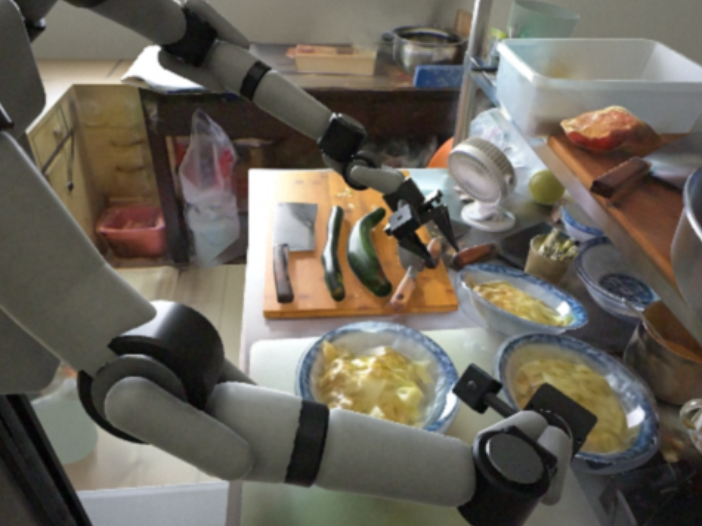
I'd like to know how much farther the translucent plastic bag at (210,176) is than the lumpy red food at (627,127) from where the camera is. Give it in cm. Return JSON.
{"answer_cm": 124.7}
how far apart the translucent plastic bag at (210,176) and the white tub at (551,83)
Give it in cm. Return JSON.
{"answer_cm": 143.2}
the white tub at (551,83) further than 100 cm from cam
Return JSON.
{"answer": false}
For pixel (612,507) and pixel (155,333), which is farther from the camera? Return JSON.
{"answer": "pixel (612,507)"}
